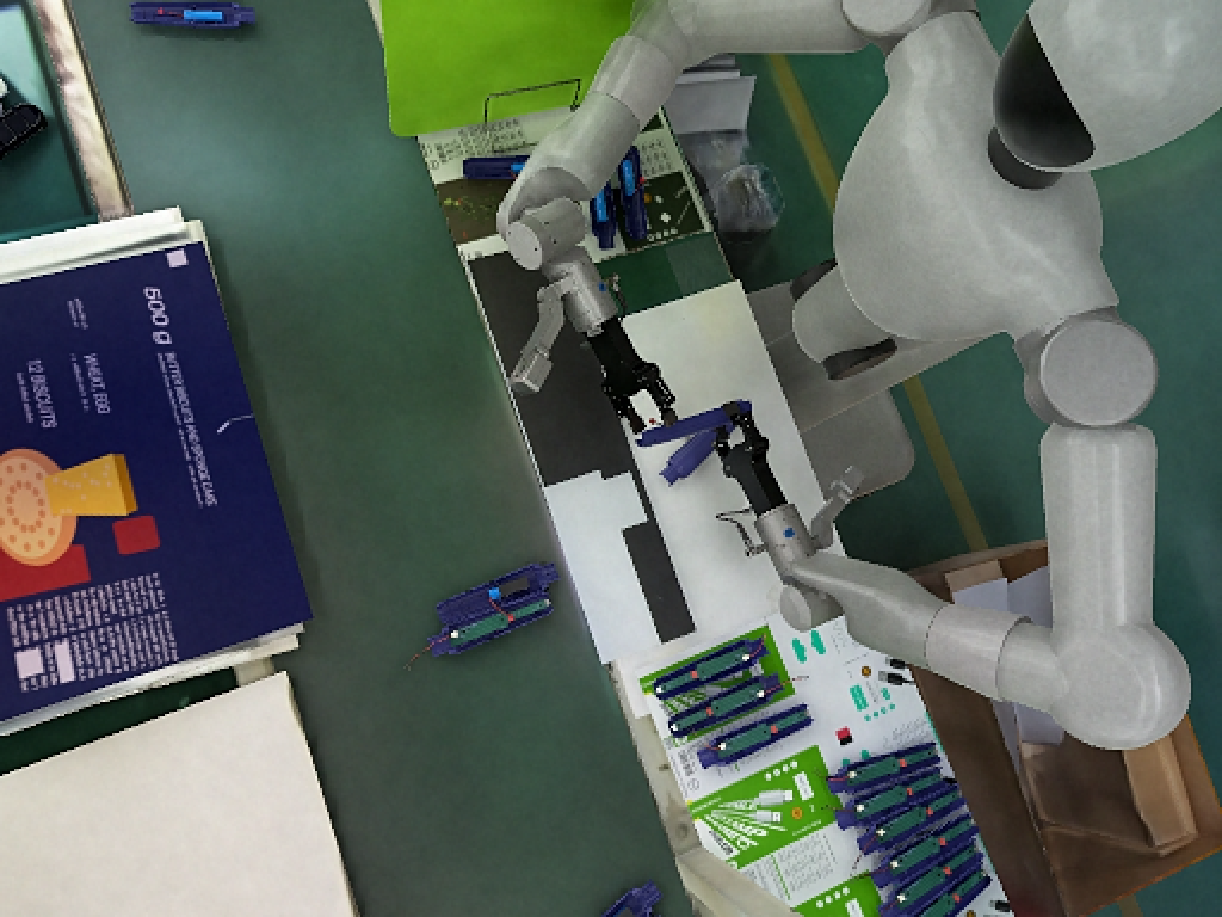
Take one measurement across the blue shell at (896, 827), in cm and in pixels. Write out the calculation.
Real span ≈ 16.7 cm
Endpoints: (859, 849), (961, 790)
Span in pixels = √((961 - 859)² + (849 - 790)²) = 118 px
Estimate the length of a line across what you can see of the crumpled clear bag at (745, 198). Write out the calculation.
Real span ≈ 16.4 cm
Endpoints: (736, 170), (758, 236)
Span in pixels = √((758 - 736)² + (236 - 170)²) = 70 px
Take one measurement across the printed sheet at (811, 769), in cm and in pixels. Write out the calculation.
Real span ≈ 36.8 cm
Endpoints: (692, 819), (930, 721)
Span in pixels = √((930 - 692)² + (819 - 721)²) = 257 px
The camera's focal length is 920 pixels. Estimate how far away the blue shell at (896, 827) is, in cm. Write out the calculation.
Distance = focal length × real span / span in pixels = 920 × 16.7 / 118 = 130.2 cm
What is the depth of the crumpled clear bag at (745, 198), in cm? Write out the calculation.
Distance = focal length × real span / span in pixels = 920 × 16.4 / 70 = 215.5 cm
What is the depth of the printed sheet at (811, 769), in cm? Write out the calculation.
Distance = focal length × real span / span in pixels = 920 × 36.8 / 257 = 131.7 cm
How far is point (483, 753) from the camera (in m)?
1.193
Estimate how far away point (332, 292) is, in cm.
128.9
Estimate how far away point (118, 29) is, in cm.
131.6
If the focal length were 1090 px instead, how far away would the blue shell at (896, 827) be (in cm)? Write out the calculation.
Distance = focal length × real span / span in pixels = 1090 × 16.7 / 118 = 154.3 cm
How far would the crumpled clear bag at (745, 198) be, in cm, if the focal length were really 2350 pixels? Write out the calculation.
Distance = focal length × real span / span in pixels = 2350 × 16.4 / 70 = 550.6 cm
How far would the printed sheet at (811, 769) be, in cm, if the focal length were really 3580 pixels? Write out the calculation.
Distance = focal length × real span / span in pixels = 3580 × 36.8 / 257 = 512.6 cm
